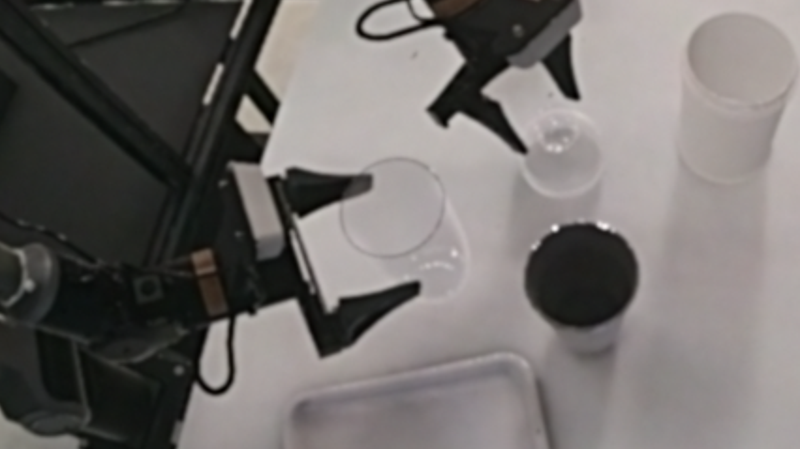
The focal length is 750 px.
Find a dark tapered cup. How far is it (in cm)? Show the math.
Position in the image: (566, 284)
Edge pixels: (541, 236), (623, 319)
Apparent span = √((623 - 541)² + (319 - 236)²) = 117 px
Real span ≈ 9.0 cm
Distance from the camera = focal length · real span / apparent span = 750 · 9.0 / 117 = 57.7 cm
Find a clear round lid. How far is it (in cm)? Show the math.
Position in the image: (573, 170)
Edge pixels: (529, 121), (593, 184)
Apparent span = √((593 - 529)² + (184 - 121)²) = 90 px
Real span ≈ 8.5 cm
Distance from the camera = focal length · real span / apparent span = 750 · 8.5 / 90 = 70.8 cm
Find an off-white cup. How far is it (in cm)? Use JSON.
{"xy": [748, 94], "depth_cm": 69.2}
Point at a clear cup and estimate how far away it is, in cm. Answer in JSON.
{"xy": [410, 196], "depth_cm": 65.3}
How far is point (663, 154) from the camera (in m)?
0.71
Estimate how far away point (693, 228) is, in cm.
67.4
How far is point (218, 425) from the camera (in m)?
0.69
